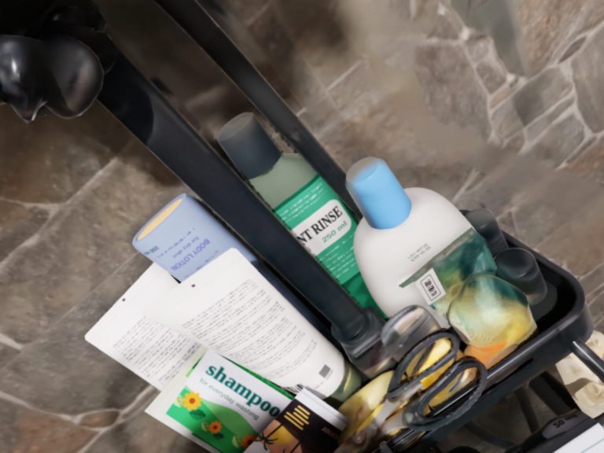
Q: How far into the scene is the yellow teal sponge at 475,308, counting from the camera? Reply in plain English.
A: Its depth is about 25.9 cm.
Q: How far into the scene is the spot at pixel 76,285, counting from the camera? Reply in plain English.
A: Its depth is about 28.7 cm.
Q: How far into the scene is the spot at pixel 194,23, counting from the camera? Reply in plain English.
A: Its depth is about 18.7 cm.
